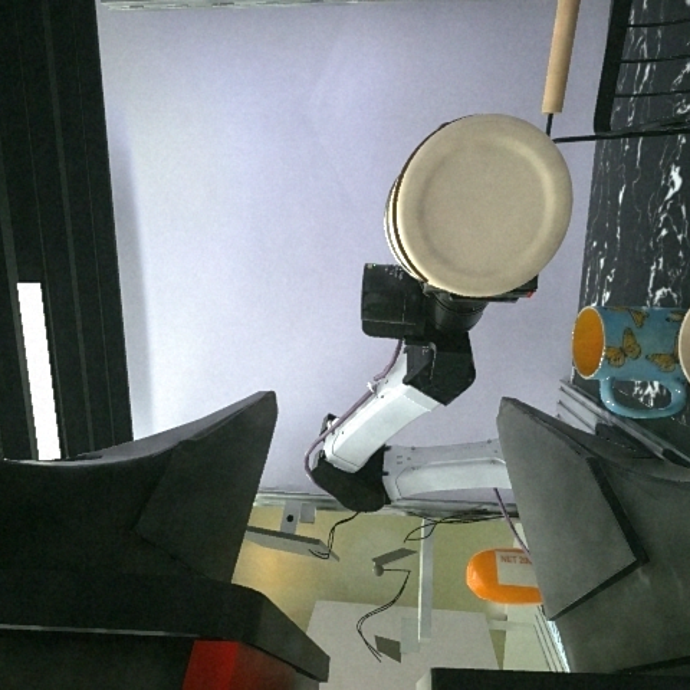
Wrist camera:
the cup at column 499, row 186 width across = 6.5 cm.
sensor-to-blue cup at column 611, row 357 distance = 42.3 cm.
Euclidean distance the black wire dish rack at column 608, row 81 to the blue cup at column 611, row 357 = 26.6 cm.
